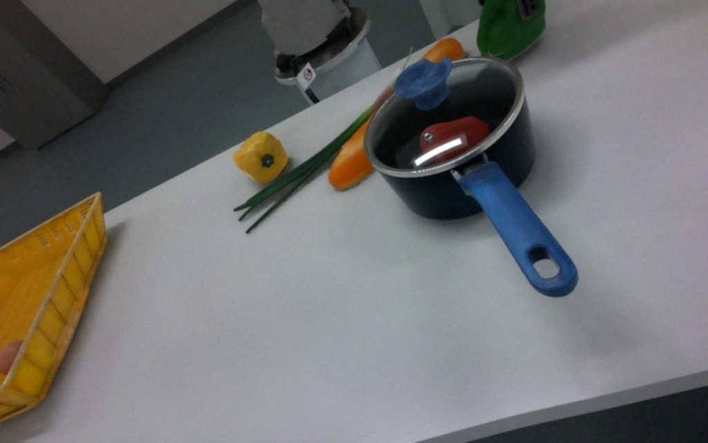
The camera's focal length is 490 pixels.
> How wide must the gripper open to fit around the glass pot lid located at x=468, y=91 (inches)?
Roughly 6.8in.
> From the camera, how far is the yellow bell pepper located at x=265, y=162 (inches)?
28.5in or so.
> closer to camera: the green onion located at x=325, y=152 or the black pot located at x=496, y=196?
The black pot is closer.
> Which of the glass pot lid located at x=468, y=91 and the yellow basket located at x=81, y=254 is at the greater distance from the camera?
That would be the yellow basket.
